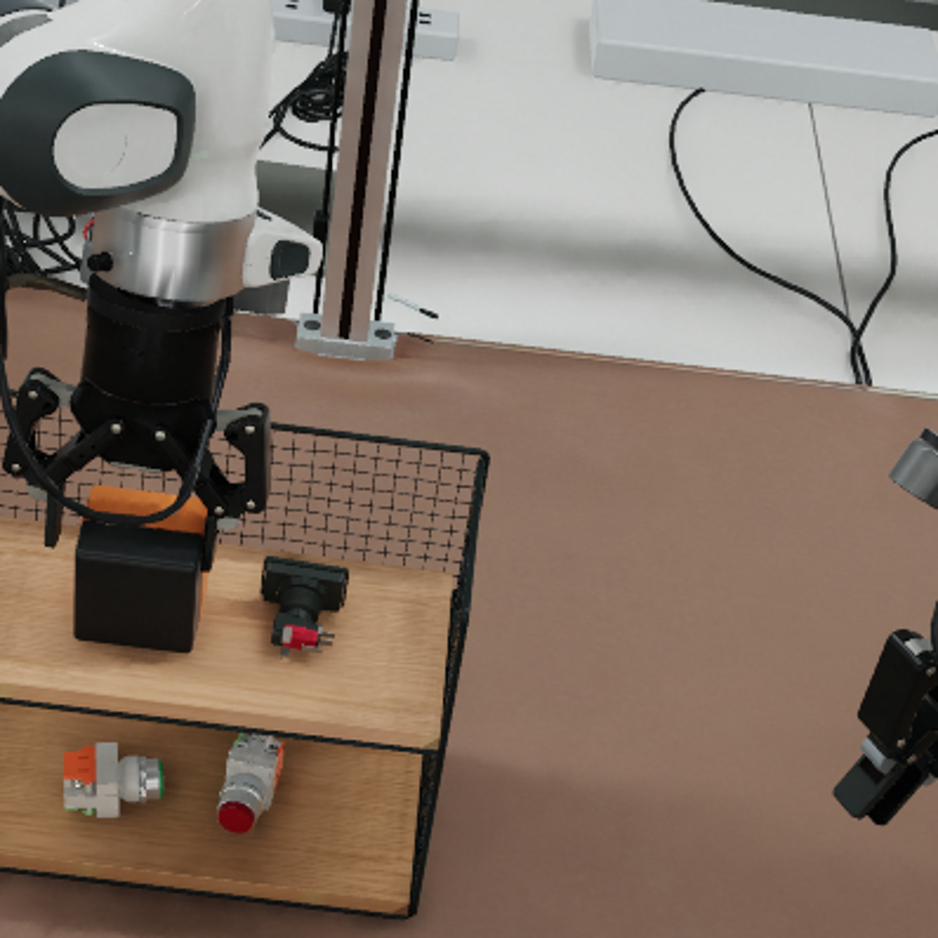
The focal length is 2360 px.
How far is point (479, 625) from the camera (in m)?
1.709
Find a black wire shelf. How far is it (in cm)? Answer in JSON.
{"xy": [357, 849], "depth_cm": 149.7}
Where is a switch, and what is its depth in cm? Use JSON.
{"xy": [291, 580], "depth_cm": 142.7}
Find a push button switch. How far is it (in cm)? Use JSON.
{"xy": [255, 774], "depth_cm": 149.5}
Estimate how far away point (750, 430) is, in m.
1.945
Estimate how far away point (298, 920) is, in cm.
146.8
